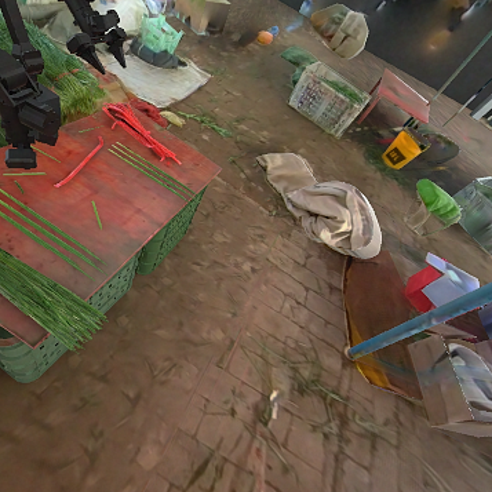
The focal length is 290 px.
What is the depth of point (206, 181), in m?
1.131
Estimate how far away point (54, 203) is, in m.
0.825
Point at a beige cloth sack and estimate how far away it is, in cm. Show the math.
Position in the image: (314, 206)
Edges: (264, 175), (381, 239)
Span in pixels = sqrt((381 - 264)^2 + (239 - 175)^2) = 133 px
Actual span ≈ 85.7 cm
Depth = focal length * actual span / span in pixels = 290 * 85.7 / 133 = 186.9 cm
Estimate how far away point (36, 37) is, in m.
1.491
